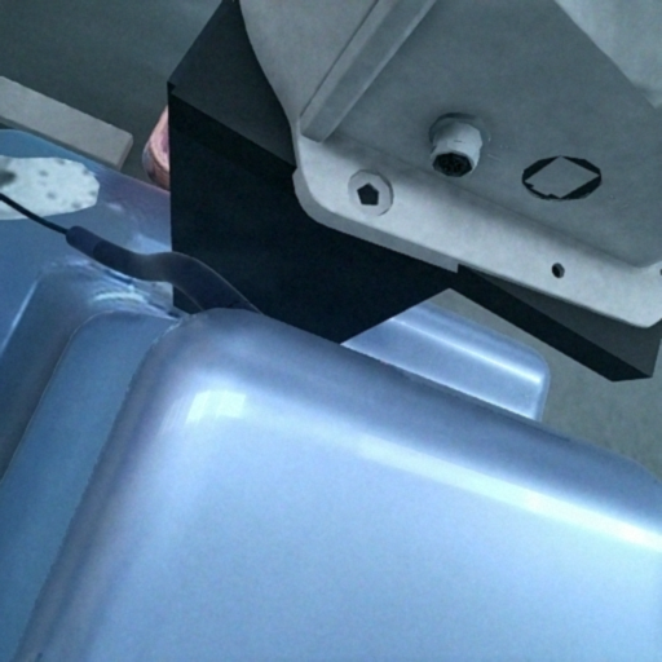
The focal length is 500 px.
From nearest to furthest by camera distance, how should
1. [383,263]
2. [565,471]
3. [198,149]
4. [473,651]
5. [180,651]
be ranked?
[180,651]
[473,651]
[565,471]
[198,149]
[383,263]

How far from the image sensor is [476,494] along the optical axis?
15.0cm

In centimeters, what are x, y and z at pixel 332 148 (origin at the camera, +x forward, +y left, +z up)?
(16.7, -0.1, 6.1)

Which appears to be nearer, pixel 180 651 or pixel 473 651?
pixel 180 651

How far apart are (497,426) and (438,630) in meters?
0.062

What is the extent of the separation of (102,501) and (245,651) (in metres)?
0.052

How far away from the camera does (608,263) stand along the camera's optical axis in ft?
0.638

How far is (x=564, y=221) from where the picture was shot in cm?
17.9

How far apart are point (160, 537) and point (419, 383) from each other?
88 millimetres

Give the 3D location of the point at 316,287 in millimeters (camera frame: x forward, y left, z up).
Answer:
(299, 9, 26)

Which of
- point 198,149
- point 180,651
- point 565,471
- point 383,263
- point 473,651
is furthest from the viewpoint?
point 383,263

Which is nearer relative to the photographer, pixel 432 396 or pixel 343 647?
pixel 343 647

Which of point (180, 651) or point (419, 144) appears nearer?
point (180, 651)

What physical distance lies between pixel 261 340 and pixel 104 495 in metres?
0.058

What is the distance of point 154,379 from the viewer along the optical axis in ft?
0.454

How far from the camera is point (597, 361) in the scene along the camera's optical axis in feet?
0.660

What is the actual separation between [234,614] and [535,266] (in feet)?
0.492

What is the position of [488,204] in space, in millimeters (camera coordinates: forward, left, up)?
(180, -57, 46)

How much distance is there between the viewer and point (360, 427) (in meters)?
0.143

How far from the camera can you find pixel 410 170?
0.173 metres

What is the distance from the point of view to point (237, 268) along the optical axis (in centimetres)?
32.6

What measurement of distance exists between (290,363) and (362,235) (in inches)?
2.25

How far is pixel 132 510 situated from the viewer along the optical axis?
0.412ft
